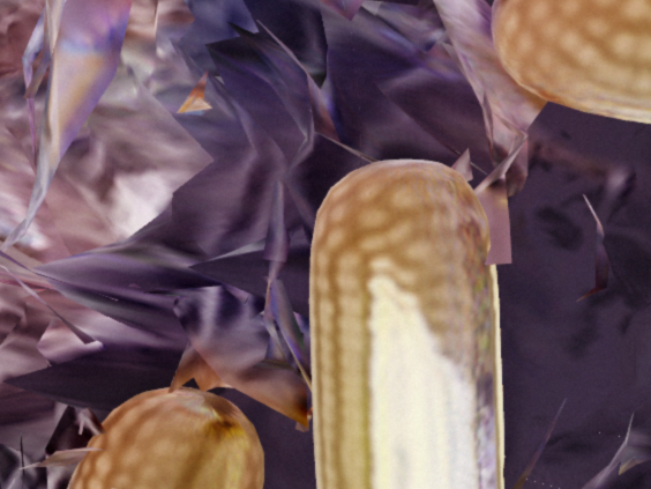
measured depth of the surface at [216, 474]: 22.5 cm
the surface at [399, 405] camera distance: 18.7 cm
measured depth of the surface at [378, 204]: 18.2 cm
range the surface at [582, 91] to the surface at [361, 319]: 8.3 cm
